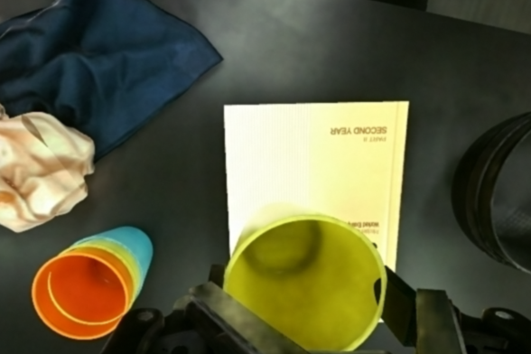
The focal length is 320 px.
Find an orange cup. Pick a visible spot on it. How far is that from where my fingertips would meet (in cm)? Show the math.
Where the fingertips would meet: pixel (295, 275), depth ~ 17.1 cm
Orange cup: pixel (79, 273), depth ~ 32.2 cm
Ahead = object depth - fingertip depth = 32.2 - 17.1 = 15.1 cm
Right of the fingertips ~ -19.7 cm
Down from the fingertips ~ 2.7 cm
Total distance = sqrt(ahead**2 + right**2 + down**2) = sqrt(15.1**2 + (-19.7)**2 + 2.7**2) = 25.0 cm
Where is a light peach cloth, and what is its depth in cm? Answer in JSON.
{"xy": [33, 169], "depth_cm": 30.4}
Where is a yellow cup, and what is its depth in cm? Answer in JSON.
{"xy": [127, 258], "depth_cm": 28.6}
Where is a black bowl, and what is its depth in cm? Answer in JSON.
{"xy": [461, 217], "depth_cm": 33.6}
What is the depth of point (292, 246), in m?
0.229
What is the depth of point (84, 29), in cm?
31.8
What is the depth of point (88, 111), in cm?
33.3
